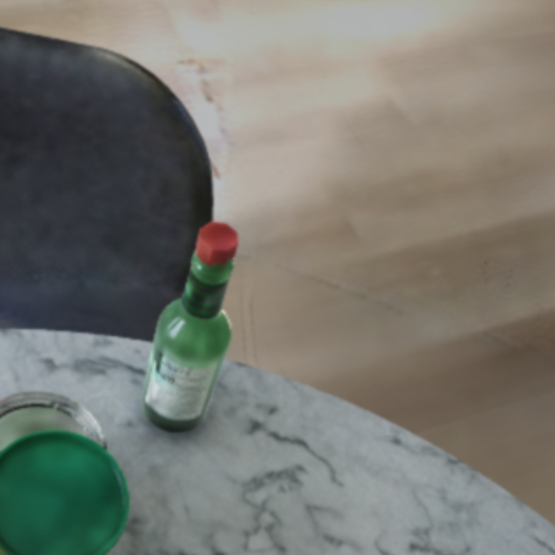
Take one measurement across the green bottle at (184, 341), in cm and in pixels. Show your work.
Physical span: about 4.8 cm
Endpoints: (155, 334), (227, 352)
Span in pixels = sqrt((227 - 155)^2 + (352 - 334)^2) = 74 px
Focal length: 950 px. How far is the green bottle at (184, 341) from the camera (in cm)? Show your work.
Depth = focal length * physical span / span in pixels = 950 * 4.8 / 74 = 61.6 cm
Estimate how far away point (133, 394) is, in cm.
69.4
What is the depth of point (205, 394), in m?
0.65
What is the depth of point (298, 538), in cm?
65.1
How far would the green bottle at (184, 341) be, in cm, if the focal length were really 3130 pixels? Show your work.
Depth = focal length * physical span / span in pixels = 3130 * 4.8 / 74 = 203.0 cm
